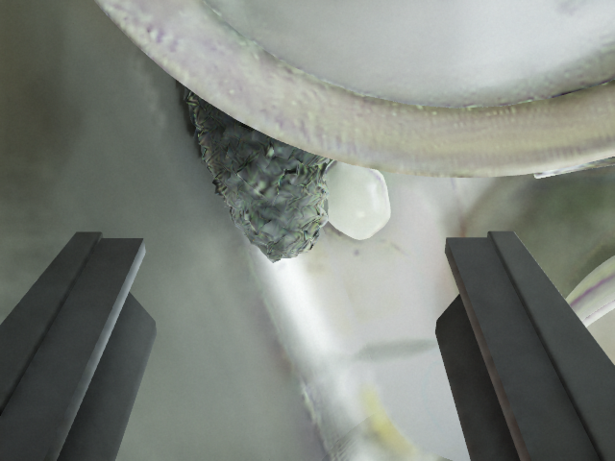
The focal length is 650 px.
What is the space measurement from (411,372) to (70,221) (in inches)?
5.50

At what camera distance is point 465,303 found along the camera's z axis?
10.1 cm

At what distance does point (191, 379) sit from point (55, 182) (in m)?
0.073

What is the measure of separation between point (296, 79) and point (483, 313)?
0.069m

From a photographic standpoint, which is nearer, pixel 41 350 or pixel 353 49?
pixel 41 350

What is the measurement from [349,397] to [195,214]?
98 millimetres

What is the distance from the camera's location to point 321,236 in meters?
0.225

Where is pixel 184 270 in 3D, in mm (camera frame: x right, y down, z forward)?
(-38, 13, 204)

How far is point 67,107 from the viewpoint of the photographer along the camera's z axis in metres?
0.168

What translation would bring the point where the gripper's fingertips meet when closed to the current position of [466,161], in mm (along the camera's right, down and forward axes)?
(32, -22, -1)

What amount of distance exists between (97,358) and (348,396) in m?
0.177

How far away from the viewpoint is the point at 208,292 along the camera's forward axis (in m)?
0.213

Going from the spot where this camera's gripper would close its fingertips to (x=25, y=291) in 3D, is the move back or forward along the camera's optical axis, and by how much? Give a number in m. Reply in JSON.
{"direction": "forward", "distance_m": 0.023}

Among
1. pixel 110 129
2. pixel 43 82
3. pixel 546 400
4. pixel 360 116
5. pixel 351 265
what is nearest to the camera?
pixel 546 400

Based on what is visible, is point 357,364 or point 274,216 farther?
point 357,364

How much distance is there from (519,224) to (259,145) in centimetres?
8.9

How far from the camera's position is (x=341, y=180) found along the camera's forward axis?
20.5 centimetres

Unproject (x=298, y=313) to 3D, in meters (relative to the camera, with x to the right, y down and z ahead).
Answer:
(-0.003, 0.030, 0.237)

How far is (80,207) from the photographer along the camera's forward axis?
0.166 metres

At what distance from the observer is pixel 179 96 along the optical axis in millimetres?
201

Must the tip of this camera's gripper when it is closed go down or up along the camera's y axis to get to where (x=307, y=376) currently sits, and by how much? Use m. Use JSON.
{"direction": "down", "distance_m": 0.046}

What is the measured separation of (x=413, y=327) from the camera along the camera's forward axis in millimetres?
235

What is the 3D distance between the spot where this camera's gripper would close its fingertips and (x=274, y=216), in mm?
65

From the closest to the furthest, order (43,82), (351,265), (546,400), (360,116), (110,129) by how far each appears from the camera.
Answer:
(546,400) < (360,116) < (43,82) < (110,129) < (351,265)

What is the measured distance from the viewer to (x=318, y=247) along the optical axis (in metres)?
0.227

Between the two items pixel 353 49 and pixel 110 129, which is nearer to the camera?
pixel 353 49

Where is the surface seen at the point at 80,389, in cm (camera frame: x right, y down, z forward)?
(-2.9, 2.0, 8.3)
